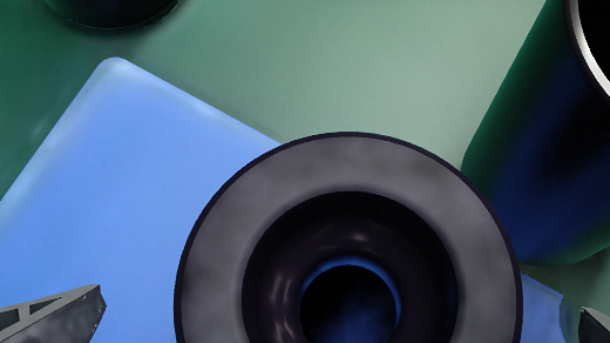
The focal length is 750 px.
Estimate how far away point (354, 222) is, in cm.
12.1
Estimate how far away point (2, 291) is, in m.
0.216
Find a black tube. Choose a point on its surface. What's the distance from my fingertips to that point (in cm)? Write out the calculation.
Where the fingertips would meet: at (342, 342), depth ≈ 12.4 cm
Black tube: at (327, 185), depth ≈ 11.2 cm
Ahead = object depth − fingertip depth = 11.2 − 12.4 = -1.2 cm
Right of the fingertips ≈ -0.2 cm
Down from the fingertips ≈ -2.6 cm
Distance = √(ahead² + right² + down²) = √((-1.2)² + (-0.2)² + (-2.6)²) = 2.9 cm
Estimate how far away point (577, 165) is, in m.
0.145
